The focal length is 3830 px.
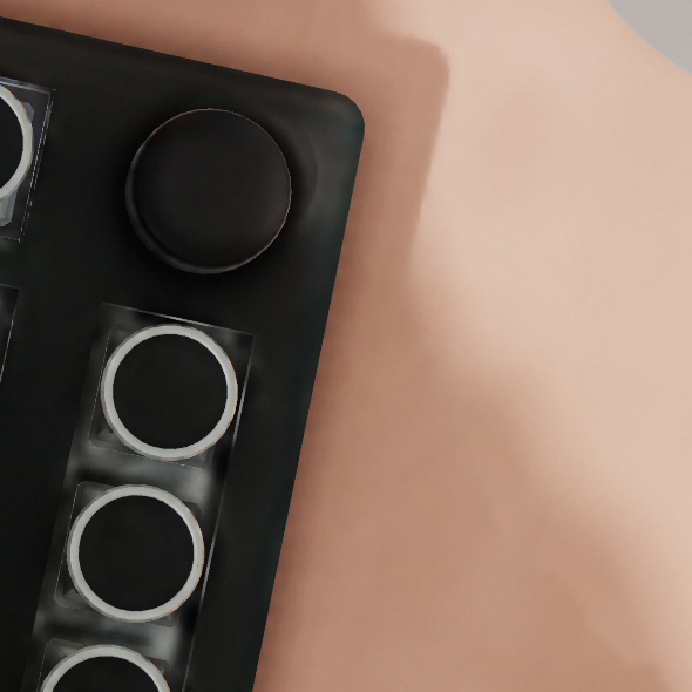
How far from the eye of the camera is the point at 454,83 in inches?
19.82

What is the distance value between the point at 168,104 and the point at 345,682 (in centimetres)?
7.9

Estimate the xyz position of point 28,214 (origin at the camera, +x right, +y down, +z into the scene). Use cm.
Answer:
(-3.9, -1.6, 46.5)

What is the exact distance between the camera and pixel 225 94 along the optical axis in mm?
469

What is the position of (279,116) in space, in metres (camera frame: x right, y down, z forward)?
(-0.008, -0.028, 0.470)

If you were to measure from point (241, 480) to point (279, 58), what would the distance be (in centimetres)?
6.4

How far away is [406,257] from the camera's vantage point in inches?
19.68

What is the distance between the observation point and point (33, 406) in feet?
1.519

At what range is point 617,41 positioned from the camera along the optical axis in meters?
0.508

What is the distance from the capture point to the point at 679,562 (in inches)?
19.73

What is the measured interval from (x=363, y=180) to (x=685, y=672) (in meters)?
0.077

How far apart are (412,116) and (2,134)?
0.221ft

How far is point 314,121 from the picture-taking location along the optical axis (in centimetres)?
47.1

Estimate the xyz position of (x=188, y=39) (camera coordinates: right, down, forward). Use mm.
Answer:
(-21, -40, 499)

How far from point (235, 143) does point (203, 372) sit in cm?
2.8

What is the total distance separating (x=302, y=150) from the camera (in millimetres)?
470

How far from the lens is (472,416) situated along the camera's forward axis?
1.635 feet
